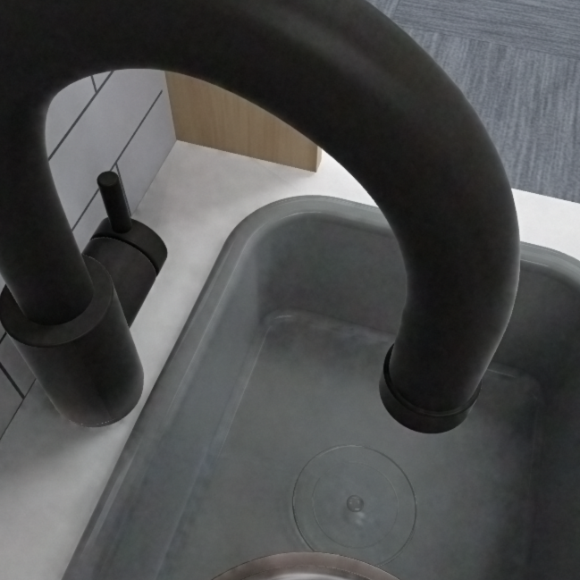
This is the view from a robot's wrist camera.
how much further is the spot at (483, 435) than the tap lever seen at (126, 232) from the cam
Tell me briefly.
Just about 8.0 centimetres.

Find the depth of the spot at (310, 152). Tell me briefly.
Its depth is about 33.0 centimetres.

Which one's nearer, the spot at (383, 387) or the spot at (320, 404)? Tell me briefly.
That's the spot at (383, 387).

Is the spot at (496, 304) less than 9.2 centimetres out from the lens?
no

Answer this for the image: the spot at (140, 520) closer to the camera than the spot at (483, 131)?
no

How far from the tap lever seen at (126, 232) is the spot at (496, 304)? Tell me briefly.
Looks like 15.3 centimetres.

